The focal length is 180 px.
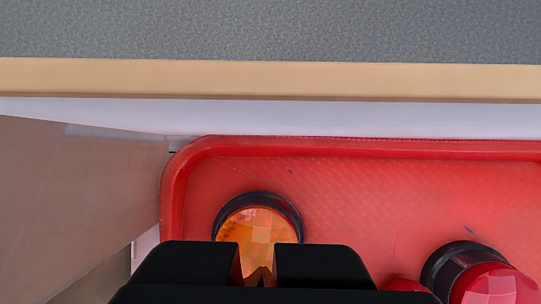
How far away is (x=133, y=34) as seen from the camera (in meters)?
0.91

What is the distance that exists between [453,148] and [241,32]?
100.4cm

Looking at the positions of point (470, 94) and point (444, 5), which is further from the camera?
point (444, 5)

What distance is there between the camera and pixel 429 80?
36 mm

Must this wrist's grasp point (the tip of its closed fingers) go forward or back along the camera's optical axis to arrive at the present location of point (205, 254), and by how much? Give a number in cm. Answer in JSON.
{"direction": "back", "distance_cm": 9.7}

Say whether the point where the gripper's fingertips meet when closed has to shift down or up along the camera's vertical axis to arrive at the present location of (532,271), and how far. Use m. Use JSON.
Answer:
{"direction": "down", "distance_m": 0.030}

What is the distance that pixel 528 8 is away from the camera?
912mm

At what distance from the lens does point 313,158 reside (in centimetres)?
18.1

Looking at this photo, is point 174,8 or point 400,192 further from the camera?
point 174,8

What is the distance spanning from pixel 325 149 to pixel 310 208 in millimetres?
60

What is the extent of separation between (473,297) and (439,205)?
7.4 cm

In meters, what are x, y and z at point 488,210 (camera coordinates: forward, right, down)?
(0.182, 0.217, 0.058)

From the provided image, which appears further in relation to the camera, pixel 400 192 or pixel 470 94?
pixel 400 192

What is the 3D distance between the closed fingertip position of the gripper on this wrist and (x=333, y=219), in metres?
0.09

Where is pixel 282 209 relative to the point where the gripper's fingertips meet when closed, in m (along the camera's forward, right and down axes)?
(0.024, 0.017, -0.039)

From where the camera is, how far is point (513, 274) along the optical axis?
15.0cm

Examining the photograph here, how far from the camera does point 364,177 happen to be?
181mm

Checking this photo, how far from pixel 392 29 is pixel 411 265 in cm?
113.0

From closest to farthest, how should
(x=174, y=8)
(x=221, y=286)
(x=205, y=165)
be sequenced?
(x=221, y=286) < (x=205, y=165) < (x=174, y=8)

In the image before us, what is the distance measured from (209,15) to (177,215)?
1067 millimetres

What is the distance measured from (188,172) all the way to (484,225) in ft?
0.98

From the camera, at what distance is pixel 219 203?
0.18m

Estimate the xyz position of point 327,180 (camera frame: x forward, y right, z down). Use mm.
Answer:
(181, 57, 28)

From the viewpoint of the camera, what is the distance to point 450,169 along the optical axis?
0.18m

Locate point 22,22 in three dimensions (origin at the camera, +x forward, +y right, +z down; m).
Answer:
(0.911, -1.235, -0.646)

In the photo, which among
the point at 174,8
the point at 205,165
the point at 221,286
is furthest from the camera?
the point at 174,8

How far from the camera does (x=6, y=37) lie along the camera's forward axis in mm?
913
